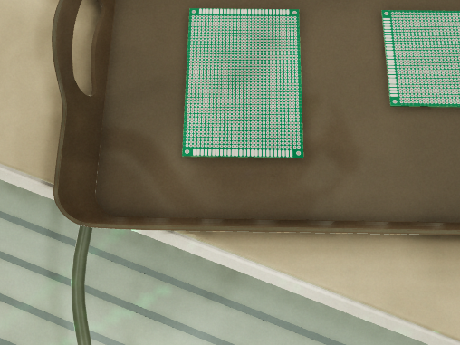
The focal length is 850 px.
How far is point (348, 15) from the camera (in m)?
0.620
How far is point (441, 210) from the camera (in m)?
0.540
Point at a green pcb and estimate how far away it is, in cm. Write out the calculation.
Position in the image: (226, 88)
Edge pixels: (185, 82), (301, 84)
Size in pixels = √((301 - 185)² + (84 - 82)²) = 116 px
Physical size ≈ 8.0 cm
Distance from the camera = focal length × physical size / size in pixels = 850 × 8.0 / 116 = 58.6 cm
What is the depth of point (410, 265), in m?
0.526
